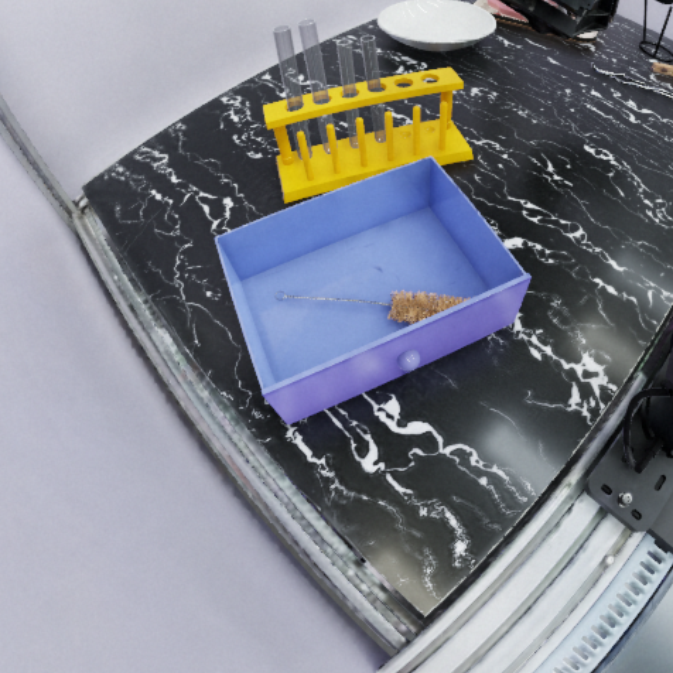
which farther the white round plate at (430, 19) vs the clear glass tube at (287, 68) ... The white round plate.
the point at (453, 221) depth ... 430 millimetres.
further back: the point at (252, 236) or the yellow test tube rack at (330, 177) ... The yellow test tube rack at (330, 177).
the blue box at (348, 260) z-depth ... 455 millimetres.
further back: the point at (26, 542) or the brown test tube brush at (420, 304) ... The brown test tube brush at (420, 304).
line length the blue box at (348, 260) to the point at (252, 236) ... 101 millimetres.
the point at (546, 407) distance from viewpoint ... 358 millimetres.
straight-line distance the white round plate at (430, 19) to the yellow test tube rack at (330, 177) ... 483 millimetres.
